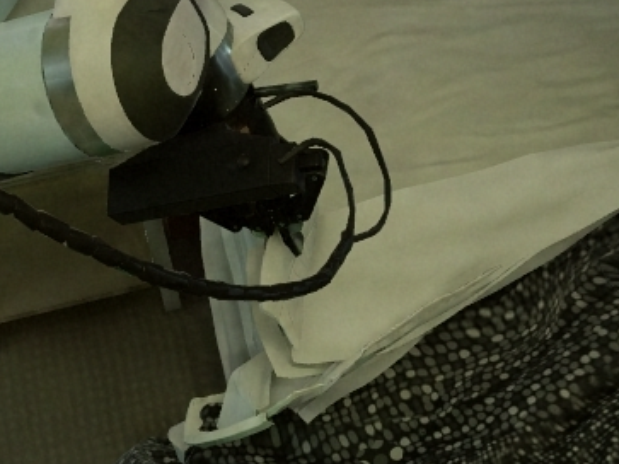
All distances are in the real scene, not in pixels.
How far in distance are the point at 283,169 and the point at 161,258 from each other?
1.089 meters

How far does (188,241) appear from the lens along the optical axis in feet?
6.631

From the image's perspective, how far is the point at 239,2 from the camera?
826mm

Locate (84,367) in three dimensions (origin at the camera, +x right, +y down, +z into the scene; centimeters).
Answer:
(-38.4, 23.1, 187.6)

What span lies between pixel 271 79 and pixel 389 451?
0.475 metres

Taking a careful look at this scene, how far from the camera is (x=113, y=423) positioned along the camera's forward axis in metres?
1.816

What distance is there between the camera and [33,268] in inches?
73.61

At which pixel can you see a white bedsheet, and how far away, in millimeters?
[437,260], 995 millimeters

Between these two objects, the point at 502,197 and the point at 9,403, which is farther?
the point at 9,403

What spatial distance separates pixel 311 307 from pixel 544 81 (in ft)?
1.517

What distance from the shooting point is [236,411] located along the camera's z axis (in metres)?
1.057

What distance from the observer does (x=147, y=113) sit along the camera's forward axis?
0.663 meters

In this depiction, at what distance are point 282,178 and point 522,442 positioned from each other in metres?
0.359

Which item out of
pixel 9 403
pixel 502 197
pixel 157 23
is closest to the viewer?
pixel 157 23

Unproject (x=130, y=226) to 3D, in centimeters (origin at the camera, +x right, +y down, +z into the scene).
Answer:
(-30.9, -1.0, 191.6)

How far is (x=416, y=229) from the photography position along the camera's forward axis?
39.08 inches

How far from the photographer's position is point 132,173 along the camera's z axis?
0.787 meters
